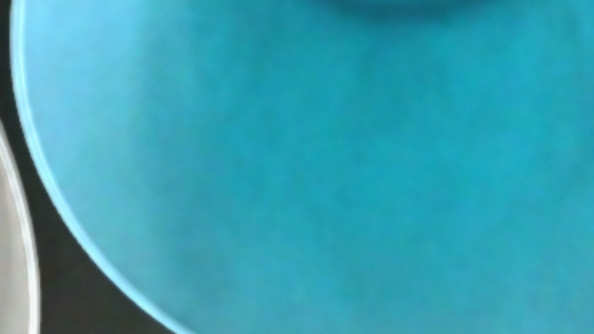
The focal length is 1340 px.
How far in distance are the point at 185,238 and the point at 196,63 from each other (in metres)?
0.030

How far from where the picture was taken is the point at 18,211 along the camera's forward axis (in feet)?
0.680

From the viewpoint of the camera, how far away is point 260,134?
176 mm

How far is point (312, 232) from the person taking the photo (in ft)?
0.543

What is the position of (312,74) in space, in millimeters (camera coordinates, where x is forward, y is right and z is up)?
(192, 2, 13)

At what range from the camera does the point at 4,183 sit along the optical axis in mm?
223

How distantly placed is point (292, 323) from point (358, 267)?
0.014 meters

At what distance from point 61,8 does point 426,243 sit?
0.181ft

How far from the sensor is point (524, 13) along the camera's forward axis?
0.197 meters

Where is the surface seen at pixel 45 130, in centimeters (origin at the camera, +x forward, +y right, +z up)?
(13.4, -2.5, 0.4)

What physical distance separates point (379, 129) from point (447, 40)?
0.024 meters

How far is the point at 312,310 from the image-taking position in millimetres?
154

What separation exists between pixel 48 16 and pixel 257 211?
41mm

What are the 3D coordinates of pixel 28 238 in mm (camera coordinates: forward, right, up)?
(210, -41, -11)

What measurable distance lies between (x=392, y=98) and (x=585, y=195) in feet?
0.131

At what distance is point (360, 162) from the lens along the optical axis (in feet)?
0.588

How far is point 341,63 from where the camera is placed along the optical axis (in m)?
0.197

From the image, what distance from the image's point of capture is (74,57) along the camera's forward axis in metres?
0.142
